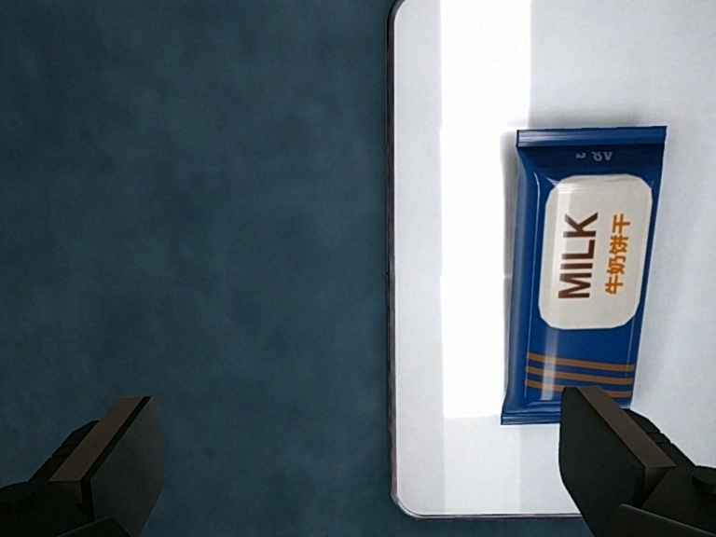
What is the depth value of the blue cookie pack at pixel (603, 275)? Report lengths in cm. A rough figure will do. Number only. 25
Report the depth value at the surface at (489, 426). Report lengths in cm. A rough figure will do. Number only. 29
Range to the surface at (403, 425)? Report lengths in cm. A rough figure will do. Number only. 29
